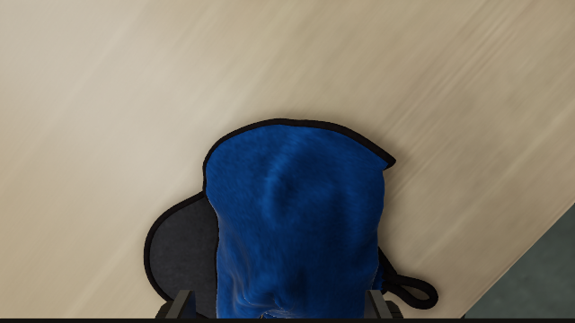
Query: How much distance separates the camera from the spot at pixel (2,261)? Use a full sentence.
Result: Looking through the camera, the spot at pixel (2,261) is about 0.318 meters away.
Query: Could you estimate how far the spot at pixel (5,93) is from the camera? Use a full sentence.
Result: The distance from the camera to the spot at pixel (5,93) is 0.295 meters.
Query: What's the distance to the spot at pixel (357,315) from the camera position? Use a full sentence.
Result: The spot at pixel (357,315) is at a depth of 0.293 meters.
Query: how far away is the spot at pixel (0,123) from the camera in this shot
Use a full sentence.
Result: The spot at pixel (0,123) lies at roughly 0.299 meters from the camera.
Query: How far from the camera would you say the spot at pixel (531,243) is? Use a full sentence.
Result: From the viewpoint of this photo, the spot at pixel (531,243) is 0.313 meters away.
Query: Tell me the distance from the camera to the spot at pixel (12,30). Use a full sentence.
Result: From the look of it, the spot at pixel (12,30) is 0.287 meters from the camera.
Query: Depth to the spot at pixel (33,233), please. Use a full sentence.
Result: From the viewpoint of this photo, the spot at pixel (33,233) is 0.314 meters away.
